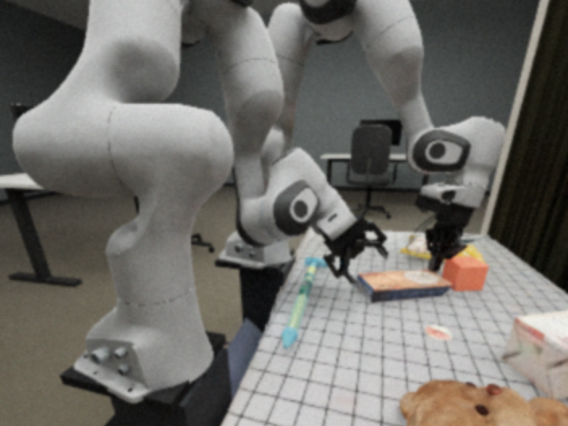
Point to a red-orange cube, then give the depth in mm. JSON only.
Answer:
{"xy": [458, 272], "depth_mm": 734}

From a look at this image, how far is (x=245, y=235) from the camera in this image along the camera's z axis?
0.635 m

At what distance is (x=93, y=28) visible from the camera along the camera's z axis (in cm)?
41.1

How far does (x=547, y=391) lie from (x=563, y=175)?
1.100 m

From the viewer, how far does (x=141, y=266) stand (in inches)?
15.27

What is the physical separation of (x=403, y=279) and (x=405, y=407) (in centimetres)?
39.6

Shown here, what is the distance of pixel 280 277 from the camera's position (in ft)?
2.866

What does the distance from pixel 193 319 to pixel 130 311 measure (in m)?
0.089

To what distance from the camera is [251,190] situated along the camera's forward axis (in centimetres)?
65.9

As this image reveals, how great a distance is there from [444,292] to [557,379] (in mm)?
312

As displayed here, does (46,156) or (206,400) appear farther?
(206,400)

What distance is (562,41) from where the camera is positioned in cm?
127.6

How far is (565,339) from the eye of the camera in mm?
421

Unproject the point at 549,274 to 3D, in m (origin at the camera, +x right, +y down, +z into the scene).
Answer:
(1.066, 0.278, 1.208)

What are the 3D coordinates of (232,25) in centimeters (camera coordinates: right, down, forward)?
(-8.9, -28.8, 57.1)

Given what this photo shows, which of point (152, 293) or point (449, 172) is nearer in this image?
point (152, 293)

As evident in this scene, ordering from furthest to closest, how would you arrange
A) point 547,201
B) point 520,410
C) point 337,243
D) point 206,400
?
point 547,201 → point 337,243 → point 206,400 → point 520,410

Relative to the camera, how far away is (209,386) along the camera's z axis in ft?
1.535
